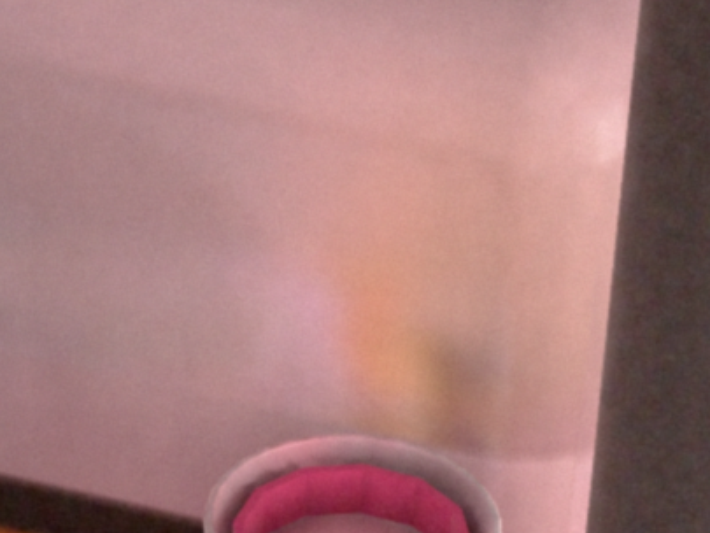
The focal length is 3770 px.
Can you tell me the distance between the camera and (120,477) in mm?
601

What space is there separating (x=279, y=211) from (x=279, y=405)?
0.116ft

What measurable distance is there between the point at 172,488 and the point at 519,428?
0.199 ft

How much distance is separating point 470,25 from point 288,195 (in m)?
0.04

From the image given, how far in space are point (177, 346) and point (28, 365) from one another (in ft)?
0.09

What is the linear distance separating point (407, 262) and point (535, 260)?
0.02m

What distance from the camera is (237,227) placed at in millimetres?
569

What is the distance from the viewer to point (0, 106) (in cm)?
57.1

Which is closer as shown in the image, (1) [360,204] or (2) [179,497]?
(1) [360,204]

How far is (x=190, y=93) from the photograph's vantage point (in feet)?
1.83

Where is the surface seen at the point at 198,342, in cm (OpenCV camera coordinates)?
(-2.4, 1.2, 58.2)

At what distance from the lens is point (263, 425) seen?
587 mm

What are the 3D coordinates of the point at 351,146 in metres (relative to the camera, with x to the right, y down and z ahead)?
(-0.001, -0.018, 0.555)

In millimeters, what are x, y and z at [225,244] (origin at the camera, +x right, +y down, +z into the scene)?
(-20, -3, 571)

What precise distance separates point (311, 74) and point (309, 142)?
1.1cm

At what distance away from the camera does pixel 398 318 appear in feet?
1.86

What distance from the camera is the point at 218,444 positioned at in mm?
591

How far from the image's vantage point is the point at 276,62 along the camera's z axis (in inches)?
21.82

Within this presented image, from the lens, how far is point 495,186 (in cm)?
55.1

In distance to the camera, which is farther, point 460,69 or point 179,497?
point 179,497
